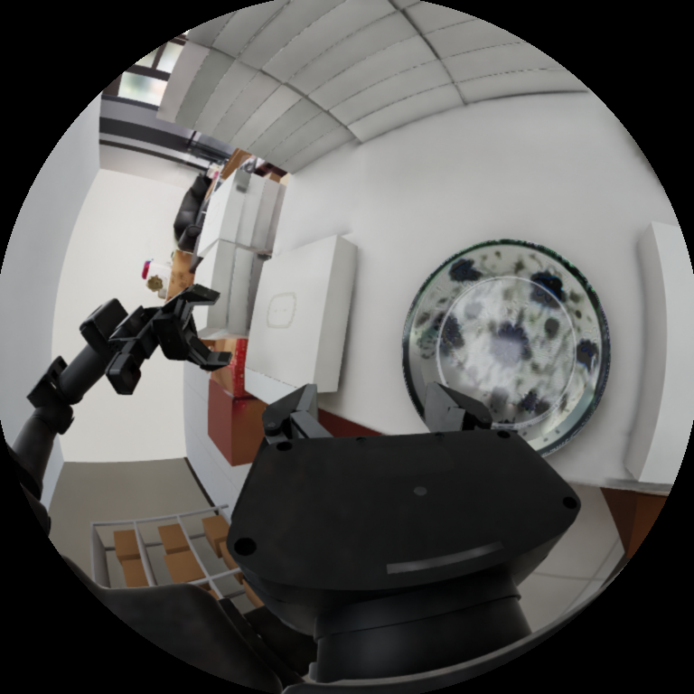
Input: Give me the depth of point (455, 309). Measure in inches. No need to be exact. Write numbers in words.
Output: eight inches
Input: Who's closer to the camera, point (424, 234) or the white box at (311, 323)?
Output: point (424, 234)
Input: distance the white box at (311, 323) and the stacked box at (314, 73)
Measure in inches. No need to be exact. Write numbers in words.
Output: fourteen inches
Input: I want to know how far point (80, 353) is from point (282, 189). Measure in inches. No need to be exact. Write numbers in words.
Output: twenty-five inches
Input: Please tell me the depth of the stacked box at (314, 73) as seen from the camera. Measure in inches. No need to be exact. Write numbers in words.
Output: seven inches
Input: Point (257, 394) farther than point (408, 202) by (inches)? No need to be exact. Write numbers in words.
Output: four inches
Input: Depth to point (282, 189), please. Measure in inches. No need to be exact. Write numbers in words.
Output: twenty-two inches
